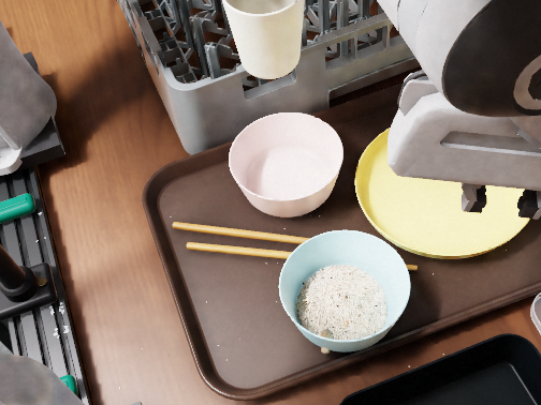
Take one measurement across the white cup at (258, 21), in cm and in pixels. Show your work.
Physical size: about 6.7 cm
Edges: (228, 19), (302, 25)
Apparent size = sqrt((302 - 228)^2 + (25 - 19)^2) = 74 px
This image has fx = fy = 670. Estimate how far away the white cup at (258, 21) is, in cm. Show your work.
Distance = focal length * physical size / apparent size = 670 * 6.7 / 74 = 60.7 cm
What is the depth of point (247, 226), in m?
0.713
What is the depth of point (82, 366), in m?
0.635
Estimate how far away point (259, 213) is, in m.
0.720
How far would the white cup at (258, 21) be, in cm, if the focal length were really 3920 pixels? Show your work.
Distance = focal length * physical size / apparent size = 3920 * 6.7 / 74 = 354.9 cm
